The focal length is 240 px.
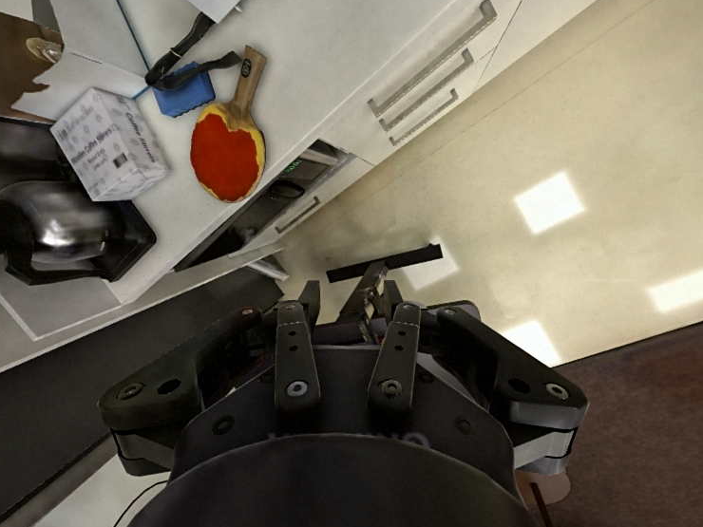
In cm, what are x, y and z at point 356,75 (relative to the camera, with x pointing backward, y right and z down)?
(-35.6, 1.0, -28.1)

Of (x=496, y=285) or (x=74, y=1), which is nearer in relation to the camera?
(x=74, y=1)

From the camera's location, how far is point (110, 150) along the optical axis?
1.427ft

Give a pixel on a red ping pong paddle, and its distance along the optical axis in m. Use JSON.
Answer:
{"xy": [227, 146], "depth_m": 0.431}

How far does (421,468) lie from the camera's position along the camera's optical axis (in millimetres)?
31

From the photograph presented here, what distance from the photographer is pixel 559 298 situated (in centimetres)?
114.1

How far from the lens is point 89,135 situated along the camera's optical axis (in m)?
0.437

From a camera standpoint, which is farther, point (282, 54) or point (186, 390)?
point (282, 54)

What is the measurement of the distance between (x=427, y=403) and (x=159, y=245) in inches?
26.54

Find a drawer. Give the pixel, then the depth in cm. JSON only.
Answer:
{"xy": [438, 101], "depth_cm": 75.5}

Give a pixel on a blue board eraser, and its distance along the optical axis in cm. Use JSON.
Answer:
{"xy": [182, 99], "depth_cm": 41.9}

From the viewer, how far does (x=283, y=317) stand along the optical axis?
0.110 meters

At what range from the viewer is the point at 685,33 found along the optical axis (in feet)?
2.614

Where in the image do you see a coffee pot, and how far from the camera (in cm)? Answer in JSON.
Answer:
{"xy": [80, 232], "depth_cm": 48.5}

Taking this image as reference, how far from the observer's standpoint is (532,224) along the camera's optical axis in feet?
3.553

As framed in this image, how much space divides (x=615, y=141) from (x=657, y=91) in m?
0.188

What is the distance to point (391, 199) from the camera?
3.997 ft

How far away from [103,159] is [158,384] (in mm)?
583

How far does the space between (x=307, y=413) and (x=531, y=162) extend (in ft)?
4.363

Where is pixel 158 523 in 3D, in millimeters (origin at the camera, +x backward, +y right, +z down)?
(-29, -23, 31)

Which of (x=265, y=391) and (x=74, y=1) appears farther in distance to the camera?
(x=74, y=1)
